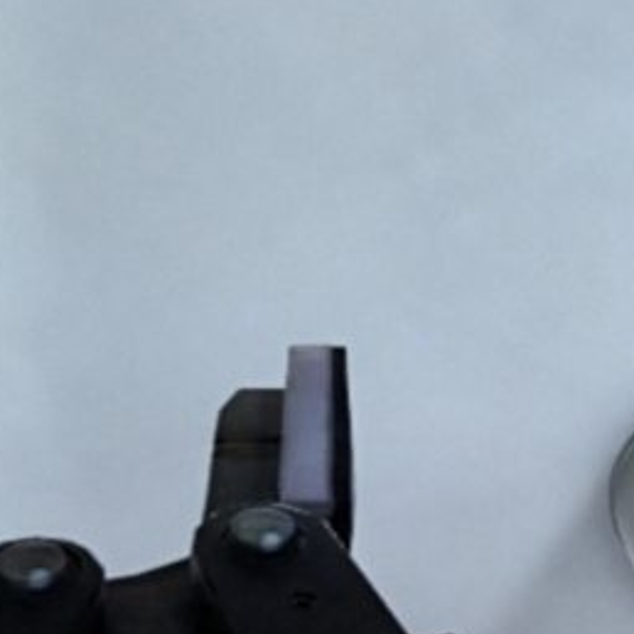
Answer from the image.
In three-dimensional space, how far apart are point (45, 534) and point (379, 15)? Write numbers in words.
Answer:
Thirteen centimetres
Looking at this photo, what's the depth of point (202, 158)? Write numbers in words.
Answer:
Twenty-nine centimetres
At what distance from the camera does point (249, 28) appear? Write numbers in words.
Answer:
Twenty-eight centimetres
